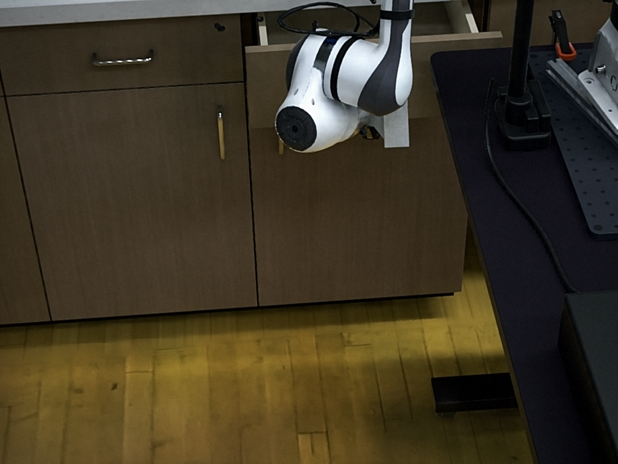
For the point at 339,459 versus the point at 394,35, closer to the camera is the point at 394,35.
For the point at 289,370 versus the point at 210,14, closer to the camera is the point at 210,14.
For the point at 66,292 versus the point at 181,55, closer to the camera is the point at 181,55.
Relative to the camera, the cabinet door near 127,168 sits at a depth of 2.44 metres.
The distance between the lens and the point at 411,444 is 2.52 metres.
